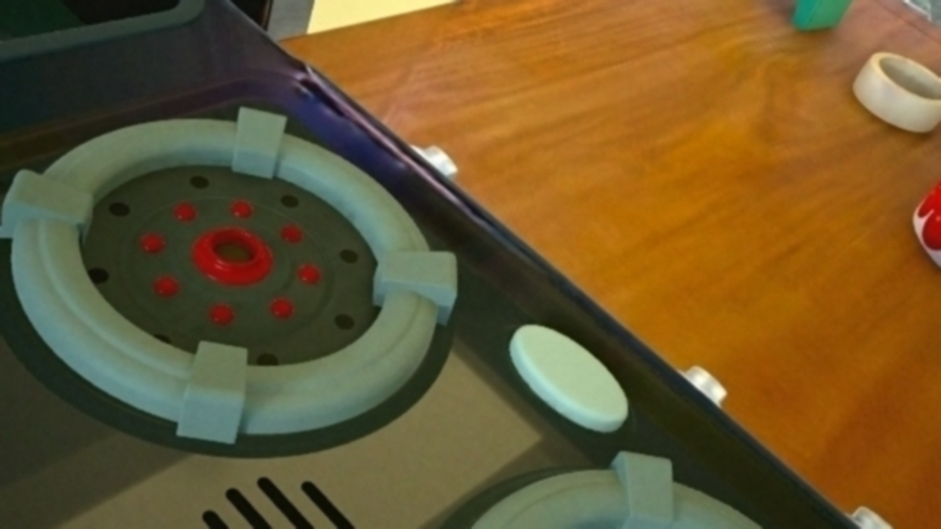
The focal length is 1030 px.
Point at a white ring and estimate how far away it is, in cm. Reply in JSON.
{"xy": [909, 102], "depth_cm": 44.3}
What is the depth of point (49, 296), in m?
0.179
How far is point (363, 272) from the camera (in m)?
0.216
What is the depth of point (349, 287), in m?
0.211
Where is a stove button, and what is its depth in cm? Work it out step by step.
Pixel: (559, 379)
Edge pixels: (519, 328), (618, 428)
Size in pixels = sqrt((618 - 519)**2 + (428 - 328)**2) = 141 px
Physical size ~ 2.9 cm
Distance = focal length * physical size / size in pixels = 1030 * 2.9 / 141 = 21.2 cm
